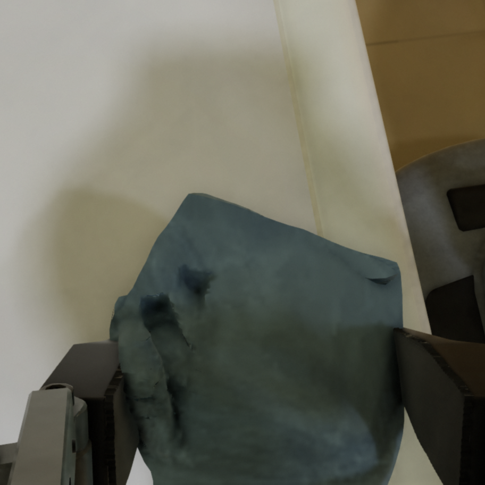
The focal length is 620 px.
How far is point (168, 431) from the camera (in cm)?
11.8
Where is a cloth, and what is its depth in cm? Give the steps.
Position in the image: (220, 282)
Opposite edges: (110, 339), (394, 339)
Size in pixels = 394 − 110 = 284 px
True size ≈ 6.6 cm
Depth = focal length × true size / size in pixels = 620 × 6.6 / 284 = 14.4 cm
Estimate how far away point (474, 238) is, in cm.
79.4
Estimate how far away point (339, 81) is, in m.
0.24
